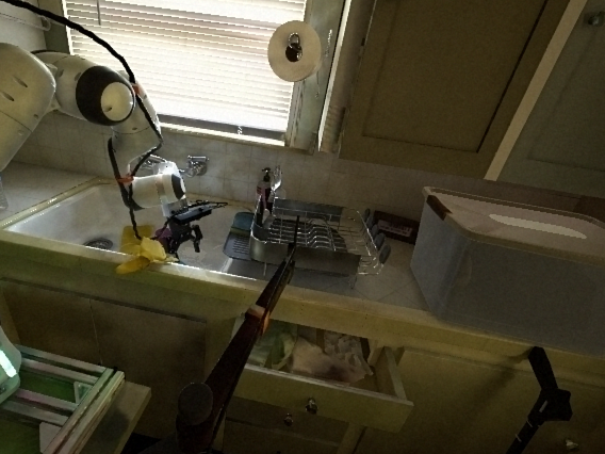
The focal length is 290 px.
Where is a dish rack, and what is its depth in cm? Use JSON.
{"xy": [319, 255], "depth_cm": 76.9}
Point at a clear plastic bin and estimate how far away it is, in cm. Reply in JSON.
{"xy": [577, 291], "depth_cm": 62.5}
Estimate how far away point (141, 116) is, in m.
0.649
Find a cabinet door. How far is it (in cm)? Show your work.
Location: (418, 63)
Opposite edges: (373, 7), (546, 48)
Apparent size = √((546 − 373)² + (48 − 7)²) = 178 px
Physical size ≈ 41.3 cm
Distance = focal length × physical size / apparent size = 290 × 41.3 / 178 = 67.3 cm
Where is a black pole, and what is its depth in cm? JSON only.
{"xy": [546, 407], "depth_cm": 65.1}
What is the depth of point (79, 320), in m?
0.894
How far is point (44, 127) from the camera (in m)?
1.260
